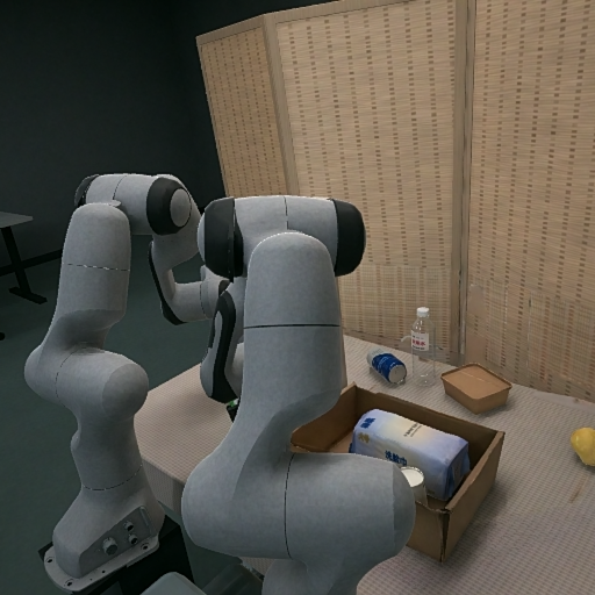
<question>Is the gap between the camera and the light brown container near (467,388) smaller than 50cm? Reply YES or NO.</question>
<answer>NO</answer>
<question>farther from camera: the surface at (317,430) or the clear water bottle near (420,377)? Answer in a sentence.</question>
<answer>The clear water bottle near (420,377) is further away.</answer>
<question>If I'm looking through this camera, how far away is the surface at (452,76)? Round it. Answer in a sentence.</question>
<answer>Its depth is about 150cm.</answer>
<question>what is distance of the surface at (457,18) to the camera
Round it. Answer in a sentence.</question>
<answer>It's roughly 144cm from the lens.</answer>
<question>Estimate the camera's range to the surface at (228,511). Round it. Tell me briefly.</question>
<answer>Around 55cm.</answer>
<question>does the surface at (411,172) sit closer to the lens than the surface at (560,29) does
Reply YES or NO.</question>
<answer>NO</answer>
